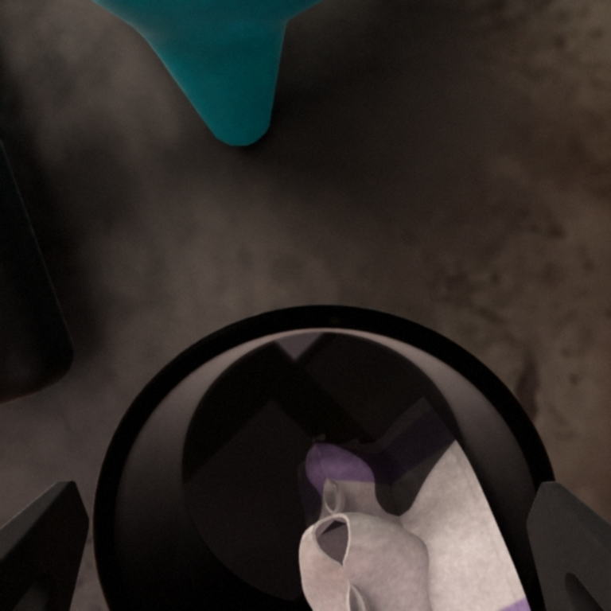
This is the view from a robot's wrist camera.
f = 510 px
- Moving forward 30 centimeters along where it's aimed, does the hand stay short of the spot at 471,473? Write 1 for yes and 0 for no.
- 0
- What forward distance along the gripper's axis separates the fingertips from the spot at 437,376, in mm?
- 181 millimeters
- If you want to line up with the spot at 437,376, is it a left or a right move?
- right
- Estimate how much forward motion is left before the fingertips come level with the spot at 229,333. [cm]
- 14.5 centimeters
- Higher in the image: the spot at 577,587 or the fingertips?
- the fingertips
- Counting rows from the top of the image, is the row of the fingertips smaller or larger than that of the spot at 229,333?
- larger
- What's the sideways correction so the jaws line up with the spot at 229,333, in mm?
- 39 millimeters to the left
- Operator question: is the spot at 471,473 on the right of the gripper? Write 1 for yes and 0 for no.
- 1
